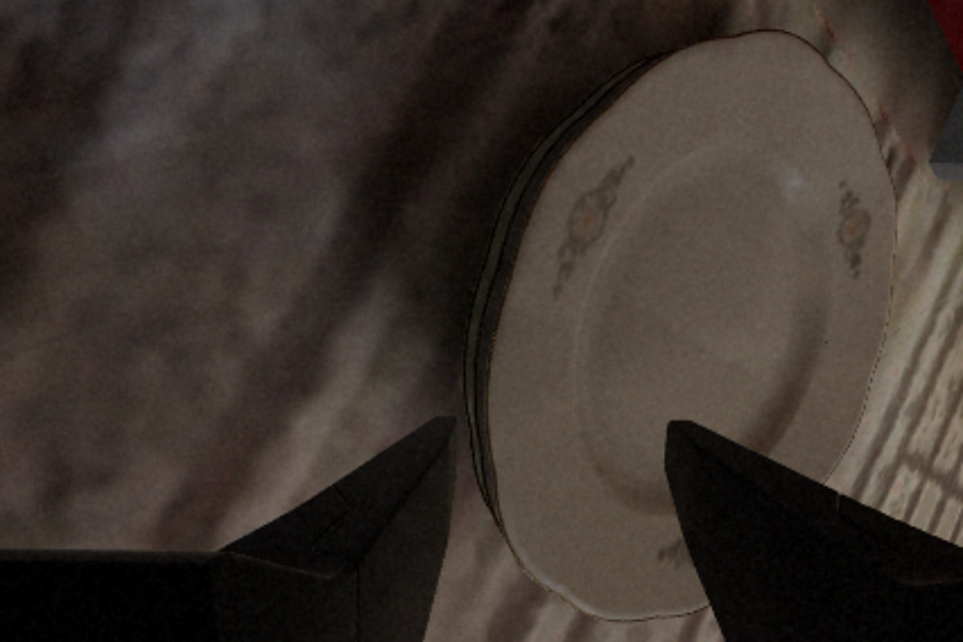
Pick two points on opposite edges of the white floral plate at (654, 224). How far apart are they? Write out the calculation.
True size ≈ 17.5 cm
Edges: (606, 621), (775, 29)
Size in the image = √((775 − 606)² + (621 − 29)²) = 616 px
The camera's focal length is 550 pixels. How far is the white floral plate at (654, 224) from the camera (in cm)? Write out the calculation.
Distance = focal length × true size ÷ size in the image = 550 × 17.5 ÷ 616 = 15.6 cm
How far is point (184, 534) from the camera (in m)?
0.134
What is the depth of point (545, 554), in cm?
14.2
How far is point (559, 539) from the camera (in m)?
0.146
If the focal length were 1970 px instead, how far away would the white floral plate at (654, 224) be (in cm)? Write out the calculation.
Distance = focal length × true size ÷ size in the image = 1970 × 17.5 ÷ 616 = 56.0 cm
